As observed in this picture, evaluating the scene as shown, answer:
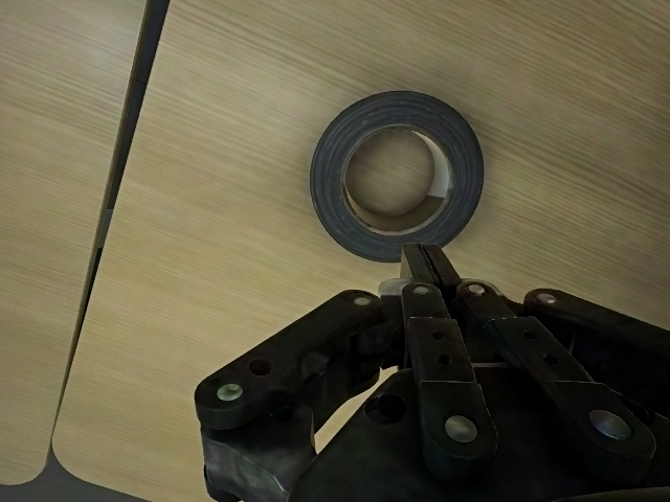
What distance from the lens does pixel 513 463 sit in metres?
0.074

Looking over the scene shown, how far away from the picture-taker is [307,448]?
83 millimetres

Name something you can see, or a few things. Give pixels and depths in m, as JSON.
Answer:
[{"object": "dark tape roll", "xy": [353, 130], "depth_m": 0.306}]

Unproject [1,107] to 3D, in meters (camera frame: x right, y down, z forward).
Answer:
(-0.266, -0.115, 0.347)

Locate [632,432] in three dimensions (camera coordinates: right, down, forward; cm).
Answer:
(5.0, 3.0, 7.2)

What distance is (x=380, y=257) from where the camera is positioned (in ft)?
1.107

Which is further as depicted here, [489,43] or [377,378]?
[489,43]

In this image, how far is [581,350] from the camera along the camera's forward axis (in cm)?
11.3

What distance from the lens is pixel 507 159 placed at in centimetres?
36.1

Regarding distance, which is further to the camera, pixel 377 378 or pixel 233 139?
pixel 233 139

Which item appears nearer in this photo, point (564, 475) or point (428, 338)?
point (564, 475)

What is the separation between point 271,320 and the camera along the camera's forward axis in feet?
1.345

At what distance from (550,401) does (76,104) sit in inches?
15.36

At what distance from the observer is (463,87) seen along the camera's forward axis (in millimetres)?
343

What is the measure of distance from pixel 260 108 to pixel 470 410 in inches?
12.52

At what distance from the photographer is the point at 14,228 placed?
0.380 meters

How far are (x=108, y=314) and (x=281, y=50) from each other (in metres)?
0.283

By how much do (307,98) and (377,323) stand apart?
0.268m
